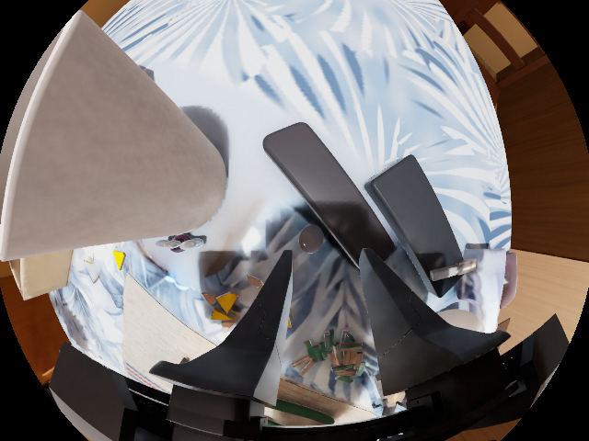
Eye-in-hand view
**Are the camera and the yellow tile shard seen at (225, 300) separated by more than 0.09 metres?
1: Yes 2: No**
1: Yes

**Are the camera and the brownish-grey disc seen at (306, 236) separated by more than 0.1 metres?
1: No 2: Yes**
2: Yes

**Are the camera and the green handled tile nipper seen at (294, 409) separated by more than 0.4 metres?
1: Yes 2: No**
2: No

